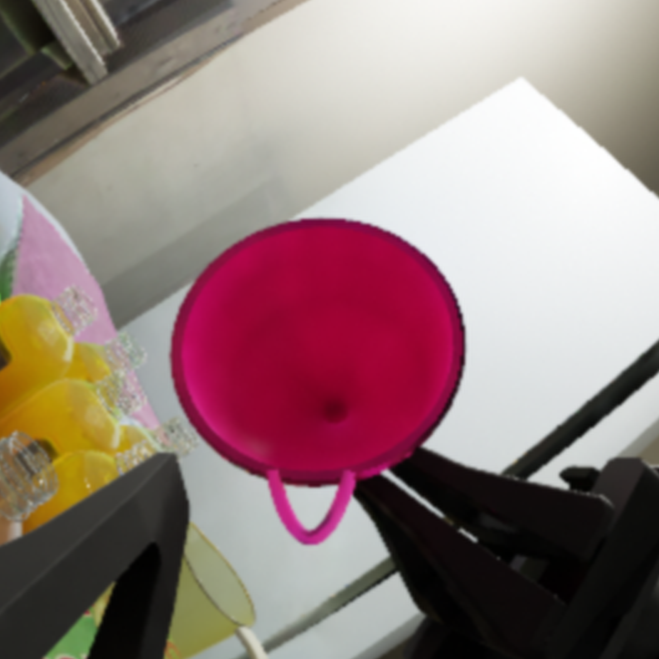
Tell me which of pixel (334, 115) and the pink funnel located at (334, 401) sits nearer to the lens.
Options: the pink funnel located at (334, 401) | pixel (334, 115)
the pink funnel located at (334, 401)
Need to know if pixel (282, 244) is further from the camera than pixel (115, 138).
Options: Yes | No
No
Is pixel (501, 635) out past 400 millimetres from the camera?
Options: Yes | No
No
